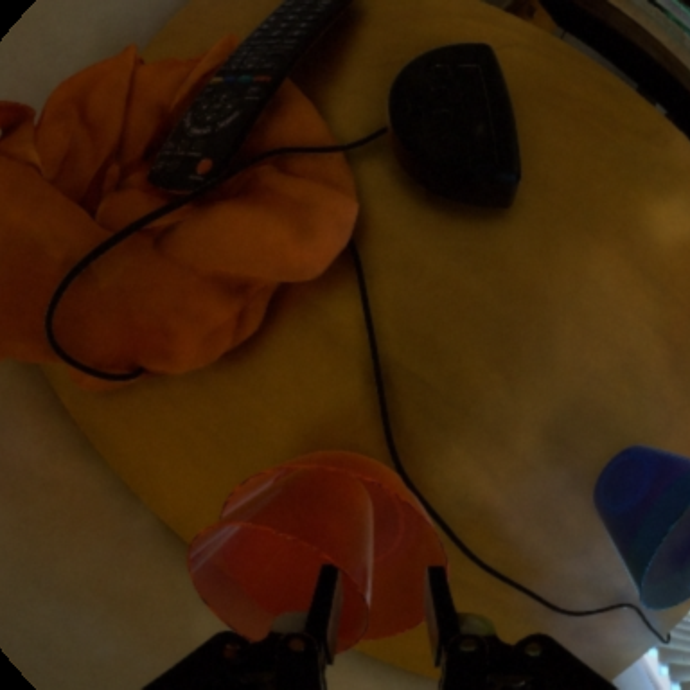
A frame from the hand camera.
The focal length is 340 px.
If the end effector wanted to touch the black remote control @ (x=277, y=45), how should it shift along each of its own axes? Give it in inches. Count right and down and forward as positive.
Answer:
(-2.5, -10.7, +1.9)
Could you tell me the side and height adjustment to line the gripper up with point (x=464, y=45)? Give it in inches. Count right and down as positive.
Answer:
(+1.7, -10.0)
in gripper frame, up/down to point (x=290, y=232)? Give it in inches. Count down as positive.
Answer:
-5.5
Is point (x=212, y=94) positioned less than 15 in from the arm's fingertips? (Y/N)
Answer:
Y
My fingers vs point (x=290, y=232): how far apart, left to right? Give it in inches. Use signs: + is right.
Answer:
-1.5
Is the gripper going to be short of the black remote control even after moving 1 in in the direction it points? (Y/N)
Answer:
Y
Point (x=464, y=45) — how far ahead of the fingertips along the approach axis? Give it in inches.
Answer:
1.4
